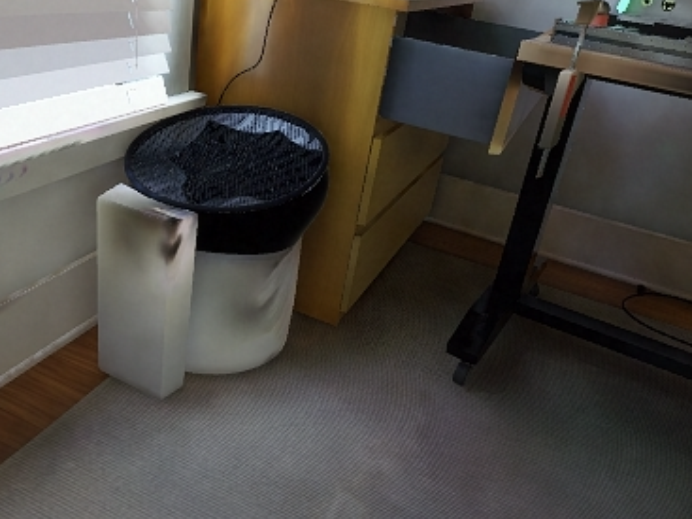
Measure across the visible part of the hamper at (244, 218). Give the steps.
Real size ≈ 54.9 cm
Opposite edges: (211, 107), (283, 345)
Size in the image = √((283 − 211)² + (345 − 107)²) = 249 px
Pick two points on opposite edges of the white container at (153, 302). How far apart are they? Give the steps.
Real size ≈ 17.9 cm
Opposite edges: (98, 287), (189, 295)
Size in the image = √((189 − 98)² + (295 − 287)²) = 91 px
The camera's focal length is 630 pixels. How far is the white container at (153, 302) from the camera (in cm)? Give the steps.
Depth = focal length × real size / size in the image = 630 × 17.9 / 91 = 123.9 cm
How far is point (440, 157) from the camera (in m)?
2.078
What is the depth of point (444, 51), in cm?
123.9
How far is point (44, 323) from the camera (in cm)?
126.9
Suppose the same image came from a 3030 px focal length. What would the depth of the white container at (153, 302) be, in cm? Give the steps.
Depth = focal length × real size / size in the image = 3030 × 17.9 / 91 = 596.0 cm
